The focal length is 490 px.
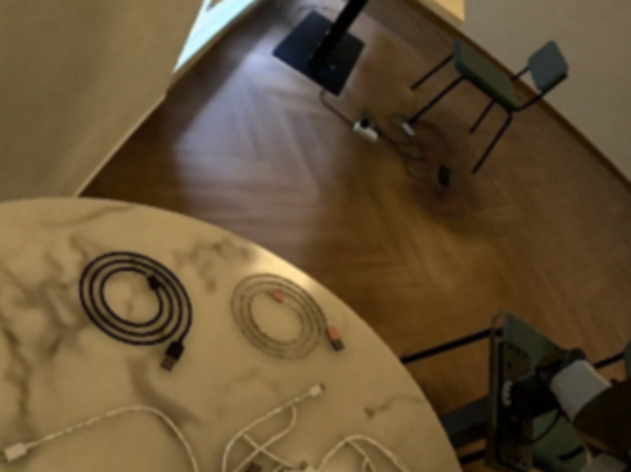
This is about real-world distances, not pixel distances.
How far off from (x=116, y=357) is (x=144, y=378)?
33mm

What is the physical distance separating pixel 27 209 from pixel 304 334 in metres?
0.34

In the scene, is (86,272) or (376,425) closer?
(86,272)

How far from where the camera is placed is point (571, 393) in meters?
0.46

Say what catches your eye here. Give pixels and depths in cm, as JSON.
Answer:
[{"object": "white cable", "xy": [8, 455], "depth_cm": 31.7}, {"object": "beige cable", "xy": [336, 342], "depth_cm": 56.3}]

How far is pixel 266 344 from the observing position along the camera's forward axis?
1.703 ft

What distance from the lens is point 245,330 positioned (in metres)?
0.52

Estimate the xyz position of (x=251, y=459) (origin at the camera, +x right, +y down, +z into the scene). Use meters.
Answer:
(-0.060, 0.215, 0.438)

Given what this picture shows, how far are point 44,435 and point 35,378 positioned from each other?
52 millimetres

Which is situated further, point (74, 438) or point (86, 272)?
point (86, 272)

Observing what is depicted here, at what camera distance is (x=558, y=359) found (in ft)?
1.80

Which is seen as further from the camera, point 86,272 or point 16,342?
point 86,272

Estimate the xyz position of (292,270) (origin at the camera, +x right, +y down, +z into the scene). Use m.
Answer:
(-0.028, 0.042, 0.601)

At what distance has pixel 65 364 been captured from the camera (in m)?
0.40

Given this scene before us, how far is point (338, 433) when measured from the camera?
1.651 feet

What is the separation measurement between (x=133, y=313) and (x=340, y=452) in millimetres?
259

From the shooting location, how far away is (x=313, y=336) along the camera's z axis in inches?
22.07

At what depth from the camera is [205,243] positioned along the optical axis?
55.6cm
